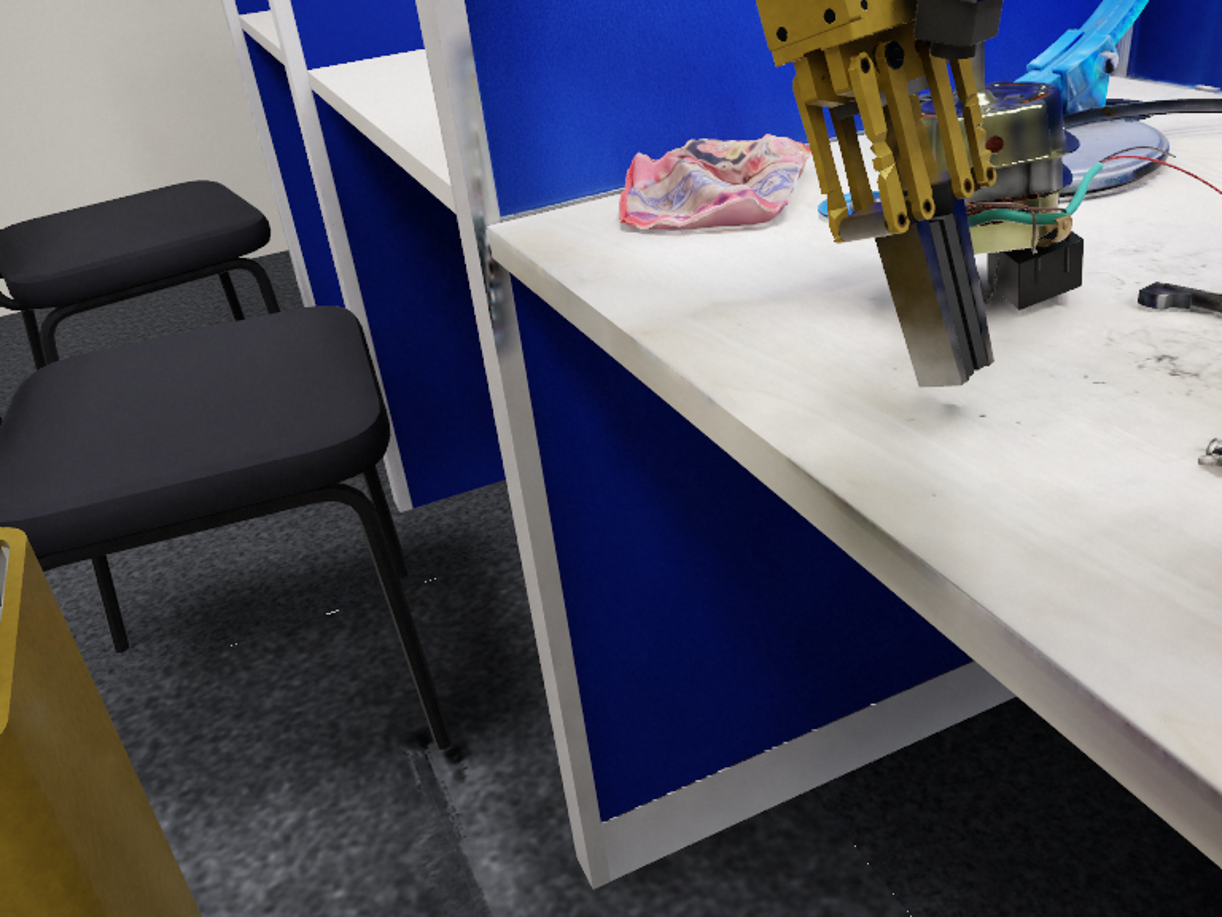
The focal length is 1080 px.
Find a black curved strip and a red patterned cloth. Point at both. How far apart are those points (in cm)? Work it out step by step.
Black curved strip: pixel (1154, 105), depth ≈ 78.8 cm
Red patterned cloth: pixel (704, 175), depth ≈ 75.2 cm
Gap in the image plane ≈ 33.8 cm
Depth gap = 78.8 − 75.2 = 3.6 cm
Total distance = √(gap in the image plane² + depth gap²) = √(33.8² + 3.6²) = 34.0 cm
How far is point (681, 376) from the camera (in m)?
0.546
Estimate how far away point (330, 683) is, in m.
1.507
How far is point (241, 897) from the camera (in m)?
1.208
